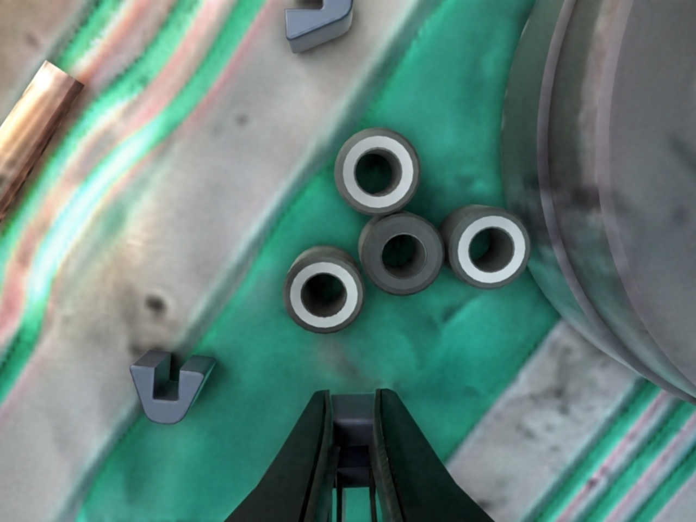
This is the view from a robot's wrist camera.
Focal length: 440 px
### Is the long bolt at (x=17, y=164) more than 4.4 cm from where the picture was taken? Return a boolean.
true

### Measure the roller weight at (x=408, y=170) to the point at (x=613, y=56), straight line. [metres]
0.041 m

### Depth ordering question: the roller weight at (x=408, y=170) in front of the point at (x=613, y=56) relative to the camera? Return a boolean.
false

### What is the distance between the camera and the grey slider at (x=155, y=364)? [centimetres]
10.7 cm

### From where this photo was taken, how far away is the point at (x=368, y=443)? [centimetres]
8.4 cm

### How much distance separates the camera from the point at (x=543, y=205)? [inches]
3.6 in

